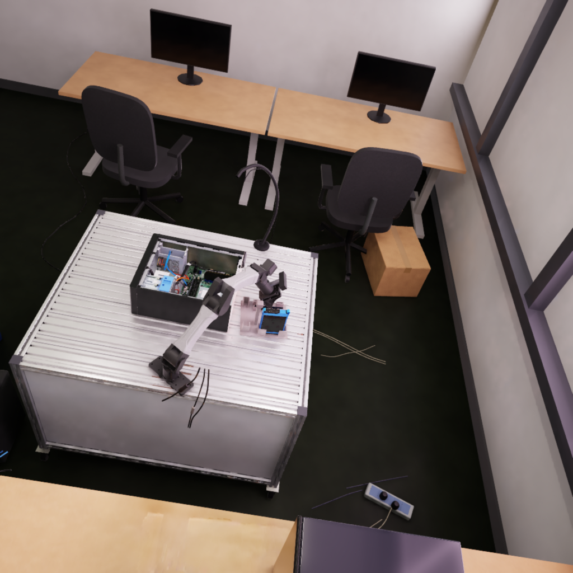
Question: Estimate, in the real 3D scene, the distance from the power strip located at (399, 505) to the parts holder tray located at (249, 322). A rough figure will do.
Answer: Close to 1.3 meters.

Question: Depth estimate for the power strip located at (399, 505), please. A rough figure will do.
Answer: Estimated at 2.6 meters.

Question: What's the depth to the carton located at (397, 256)? A rough figure will do.
Answer: It's about 3.6 meters away.

Question: How far is it from the carton located at (397, 256) over to the hard drive located at (270, 318)? A rough figure will do.
Answer: About 1.7 meters.

Question: camera to the parts holder tray located at (249, 322) distance pls
A rough figure will do.
Answer: The depth is 2.3 meters.

Question: What margin of depth does the point at (452, 474) have over the hard drive located at (270, 318)? A rough figure will do.
Answer: 0.6 meters more distance.

